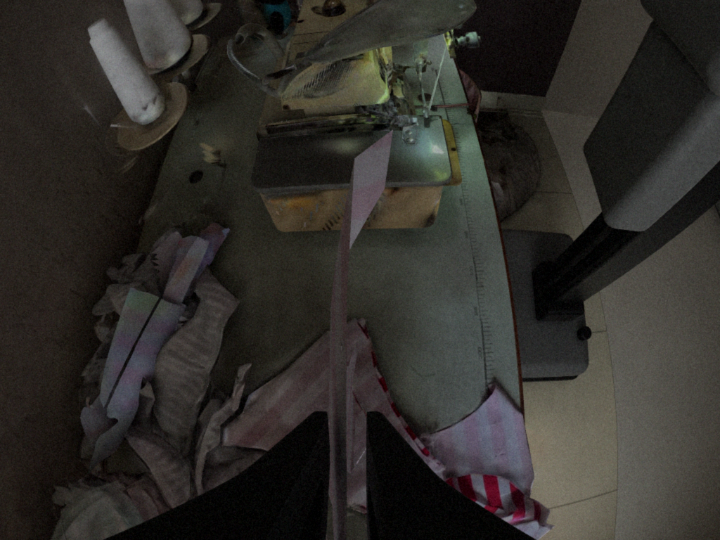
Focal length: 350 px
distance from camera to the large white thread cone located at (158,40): 36 centimetres.
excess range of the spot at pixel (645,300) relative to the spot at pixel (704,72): 92 centimetres.
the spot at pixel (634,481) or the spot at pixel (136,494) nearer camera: The spot at pixel (136,494).
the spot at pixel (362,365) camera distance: 37 centimetres.
